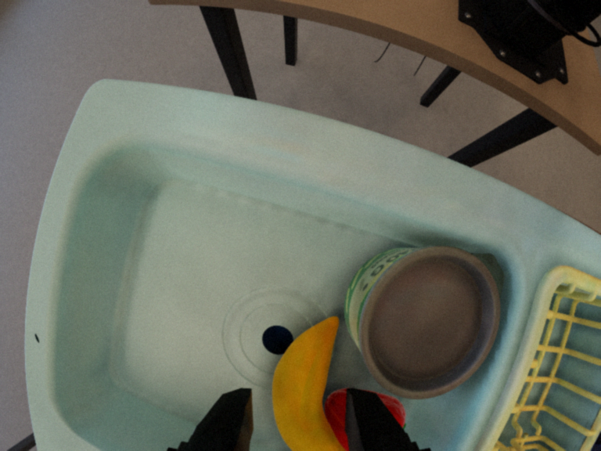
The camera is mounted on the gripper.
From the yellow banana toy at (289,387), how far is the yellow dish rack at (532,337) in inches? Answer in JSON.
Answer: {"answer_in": 4.7}
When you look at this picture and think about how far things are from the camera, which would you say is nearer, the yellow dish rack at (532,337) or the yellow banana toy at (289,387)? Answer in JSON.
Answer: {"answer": "yellow dish rack"}
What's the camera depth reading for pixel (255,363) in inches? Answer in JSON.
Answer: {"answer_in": 6.4}
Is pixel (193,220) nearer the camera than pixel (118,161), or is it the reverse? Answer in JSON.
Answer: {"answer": "pixel (118,161)"}
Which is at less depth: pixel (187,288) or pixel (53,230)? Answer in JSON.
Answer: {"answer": "pixel (53,230)"}
